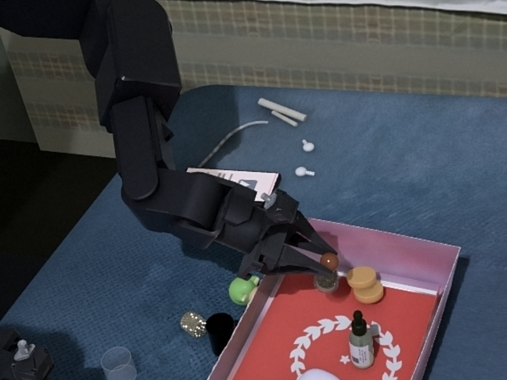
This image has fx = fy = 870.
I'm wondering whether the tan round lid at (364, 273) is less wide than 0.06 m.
yes
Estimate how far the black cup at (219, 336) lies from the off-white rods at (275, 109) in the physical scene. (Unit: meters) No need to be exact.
approx. 0.53 m
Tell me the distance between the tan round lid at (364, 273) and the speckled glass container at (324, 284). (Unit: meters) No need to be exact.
approx. 0.09 m
